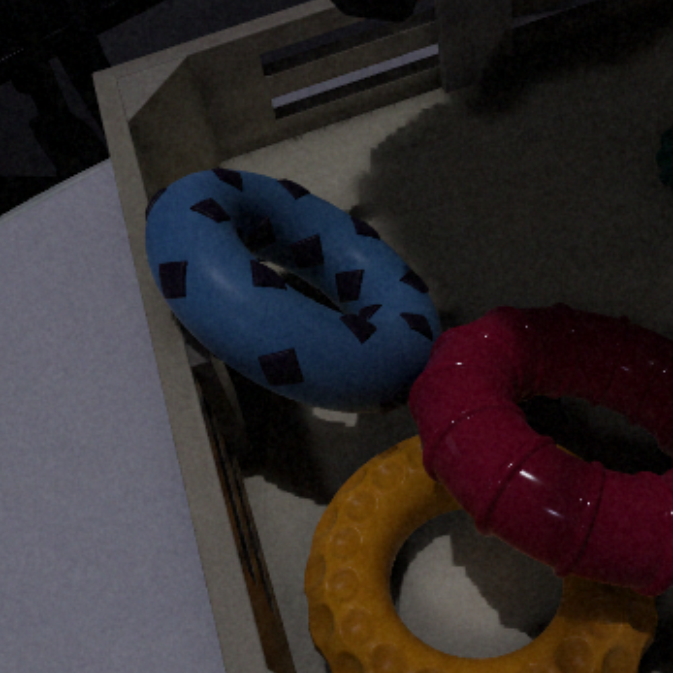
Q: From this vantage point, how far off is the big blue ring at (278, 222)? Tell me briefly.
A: The big blue ring at (278, 222) sits 27.3 centimetres from the camera.
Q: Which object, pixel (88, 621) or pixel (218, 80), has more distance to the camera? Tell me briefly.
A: Ranking pixel (88, 621) and pixel (218, 80) by depth, the farther comes out as pixel (218, 80).
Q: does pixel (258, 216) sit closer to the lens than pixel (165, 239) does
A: no
